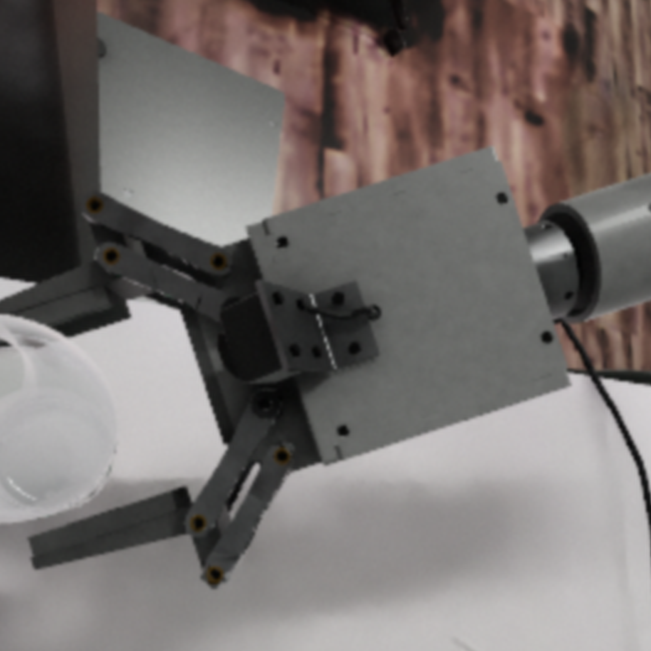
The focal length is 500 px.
Input: What's the distance to the spot at pixel (x=362, y=201) from the camera position?
Output: Roughly 0.190 m.
Input: closest to cam between the spot at pixel (x=115, y=110) and the spot at pixel (x=439, y=332)?
Output: Closer: the spot at pixel (x=439, y=332)
Input: Which one is more in the foreground, the spot at pixel (x=426, y=191) or the spot at pixel (x=105, y=189)?
Output: The closer one is the spot at pixel (x=426, y=191).
Input: Estimate the camera's range to the spot at pixel (x=407, y=295).
Output: The depth is 0.183 m.
